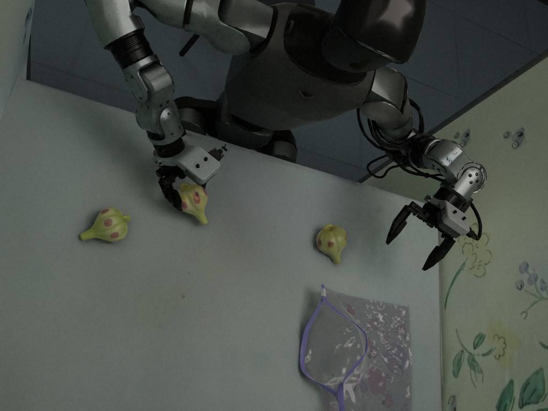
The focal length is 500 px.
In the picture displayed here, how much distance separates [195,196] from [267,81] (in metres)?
0.24

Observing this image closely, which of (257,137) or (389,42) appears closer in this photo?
(389,42)

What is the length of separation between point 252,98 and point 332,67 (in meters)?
0.16

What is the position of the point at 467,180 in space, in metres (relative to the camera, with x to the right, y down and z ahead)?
(0.339, -0.044, 0.875)

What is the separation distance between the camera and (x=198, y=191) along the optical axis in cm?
90.1

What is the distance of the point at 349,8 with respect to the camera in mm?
619

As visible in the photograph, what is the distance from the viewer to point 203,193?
35.62 inches

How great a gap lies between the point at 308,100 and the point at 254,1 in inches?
6.85

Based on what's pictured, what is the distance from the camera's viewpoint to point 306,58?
0.76 meters

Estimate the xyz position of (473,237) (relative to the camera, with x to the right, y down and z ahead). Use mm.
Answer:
(337, 55, 845)

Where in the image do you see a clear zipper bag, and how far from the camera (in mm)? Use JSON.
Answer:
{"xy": [380, 335], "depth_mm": 1040}

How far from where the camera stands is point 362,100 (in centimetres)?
83.3

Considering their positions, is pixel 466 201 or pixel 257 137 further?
pixel 257 137

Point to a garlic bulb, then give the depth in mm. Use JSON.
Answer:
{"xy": [197, 202], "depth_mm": 892}

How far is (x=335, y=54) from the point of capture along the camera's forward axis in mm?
691

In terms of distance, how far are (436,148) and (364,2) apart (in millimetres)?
361

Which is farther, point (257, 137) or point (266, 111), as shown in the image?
point (257, 137)

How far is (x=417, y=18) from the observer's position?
2.028 feet

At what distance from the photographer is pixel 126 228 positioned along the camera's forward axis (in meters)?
0.86
